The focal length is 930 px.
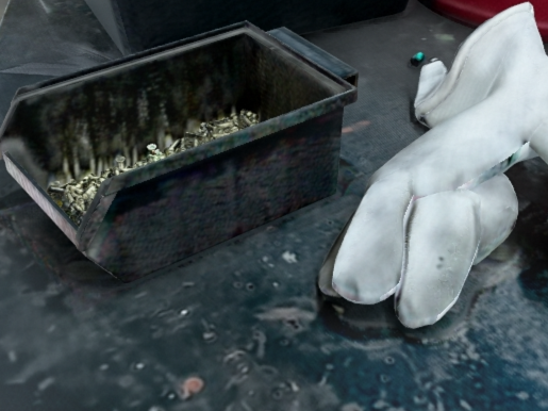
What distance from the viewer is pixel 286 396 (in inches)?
16.34

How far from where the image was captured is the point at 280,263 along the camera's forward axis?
0.491m

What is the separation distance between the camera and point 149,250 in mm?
473

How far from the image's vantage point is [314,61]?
1.725 ft

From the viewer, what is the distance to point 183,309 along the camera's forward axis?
462mm

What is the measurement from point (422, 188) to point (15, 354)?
216 mm

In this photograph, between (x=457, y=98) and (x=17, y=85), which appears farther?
(x=17, y=85)

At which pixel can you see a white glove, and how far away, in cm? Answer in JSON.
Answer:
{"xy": [431, 244], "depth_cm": 46.1}

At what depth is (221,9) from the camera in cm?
65.3

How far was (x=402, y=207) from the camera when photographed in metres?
0.469

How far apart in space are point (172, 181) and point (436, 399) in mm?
164

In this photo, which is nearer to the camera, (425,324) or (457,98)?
(425,324)

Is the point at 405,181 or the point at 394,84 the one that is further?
the point at 394,84

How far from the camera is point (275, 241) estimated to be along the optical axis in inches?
19.92

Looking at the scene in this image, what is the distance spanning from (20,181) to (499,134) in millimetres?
256

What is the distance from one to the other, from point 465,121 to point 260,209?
125mm

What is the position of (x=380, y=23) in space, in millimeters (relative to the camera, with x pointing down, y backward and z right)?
(-142, -727, 83)

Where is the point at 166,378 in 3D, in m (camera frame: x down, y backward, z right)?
(0.079, -0.425, -0.049)
